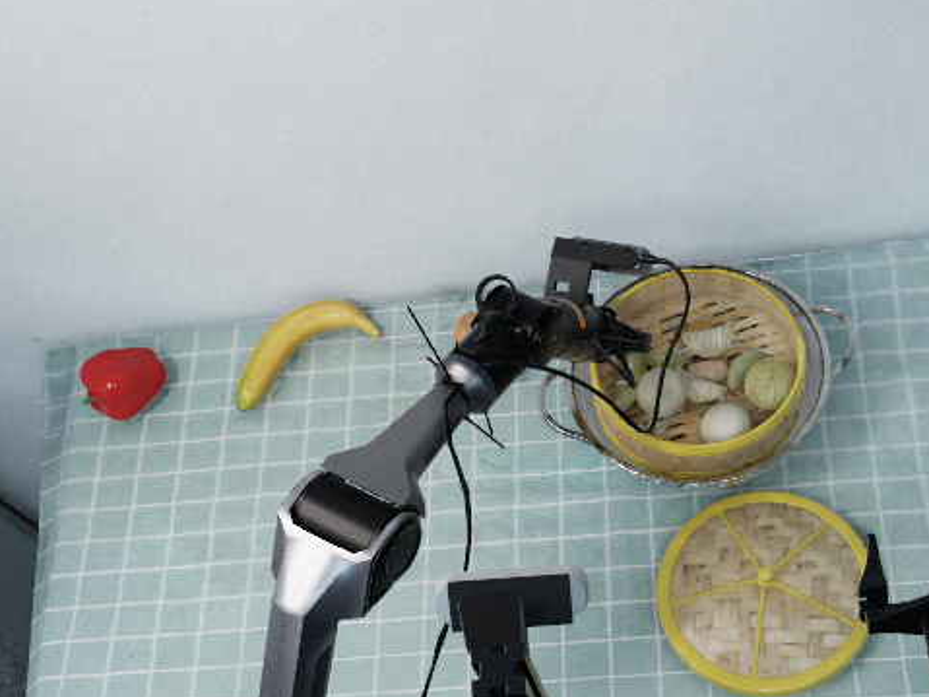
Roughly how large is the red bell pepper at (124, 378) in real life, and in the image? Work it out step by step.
Actual size ≈ 8.2 cm
Edge pixels: (124, 347), (124, 420)
Size in pixels = 420 - 347 = 73 px
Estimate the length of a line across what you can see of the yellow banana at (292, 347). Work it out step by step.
Actual size ≈ 15.5 cm
Edge pixels: (238, 378), (358, 310)
Size in pixels = √((358 - 238)² + (378 - 310)²) = 138 px
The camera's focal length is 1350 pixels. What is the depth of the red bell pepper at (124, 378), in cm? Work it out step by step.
Distance = focal length × actual size / size in pixels = 1350 × 8.2 / 73 = 151.6 cm
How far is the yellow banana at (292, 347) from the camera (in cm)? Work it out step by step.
Distance = focal length × actual size / size in pixels = 1350 × 15.5 / 138 = 151.6 cm
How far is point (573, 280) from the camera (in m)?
1.284
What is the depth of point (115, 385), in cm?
148.4
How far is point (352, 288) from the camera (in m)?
1.559
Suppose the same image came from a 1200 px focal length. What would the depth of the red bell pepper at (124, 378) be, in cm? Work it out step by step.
Distance = focal length × actual size / size in pixels = 1200 × 8.2 / 73 = 134.8 cm
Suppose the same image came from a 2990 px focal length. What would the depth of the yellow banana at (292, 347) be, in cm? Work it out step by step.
Distance = focal length × actual size / size in pixels = 2990 × 15.5 / 138 = 335.8 cm
